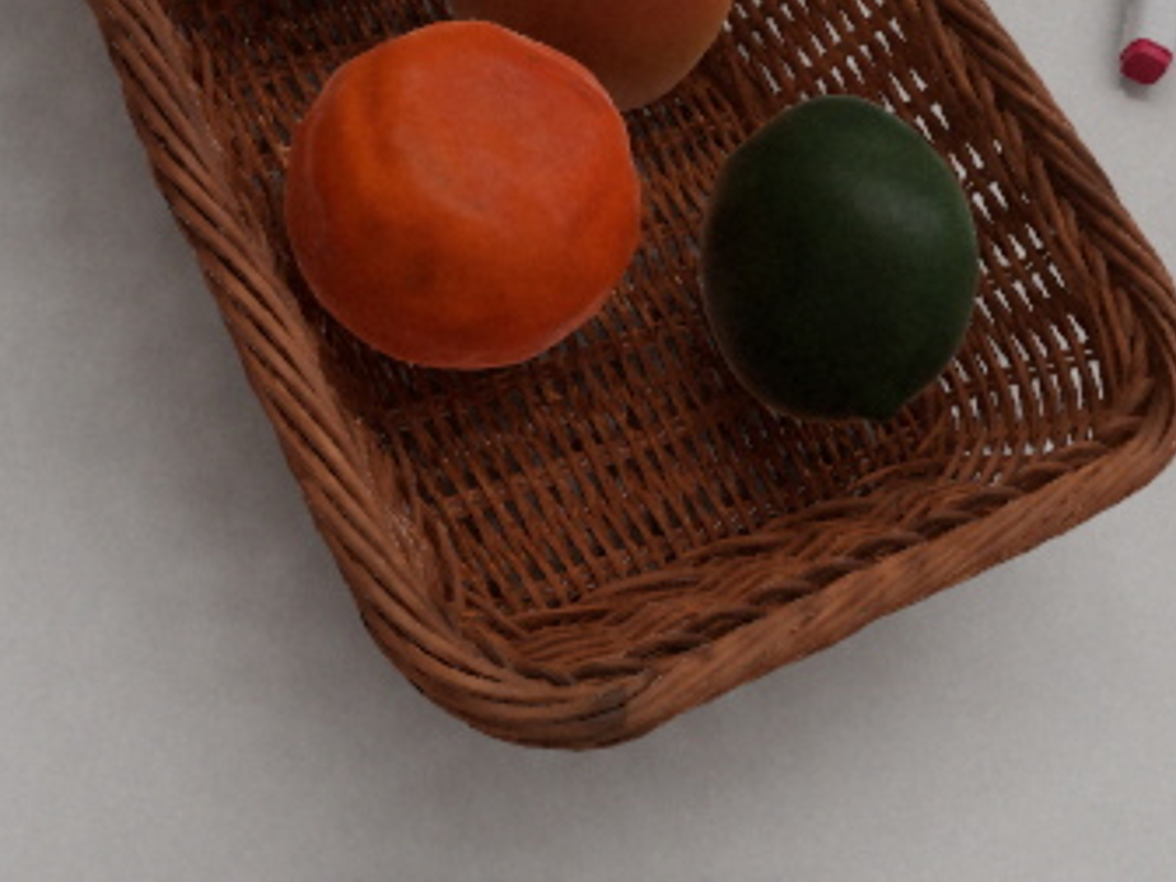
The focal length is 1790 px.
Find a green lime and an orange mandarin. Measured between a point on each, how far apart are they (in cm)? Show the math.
Green lime: at (862, 274), depth: about 36.6 cm
Orange mandarin: at (509, 138), depth: about 35.7 cm
Difference in the image plane: about 7.6 cm
Depth difference = 36.6 - 35.7 = 0.9 cm
Distance = sqrt(difference in the image plane^2 + depth difference^2) = sqrt(7.6^2 + 0.9^2) = 7.7 cm
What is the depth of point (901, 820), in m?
0.397
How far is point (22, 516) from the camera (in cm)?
36.1
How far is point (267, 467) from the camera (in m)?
0.385
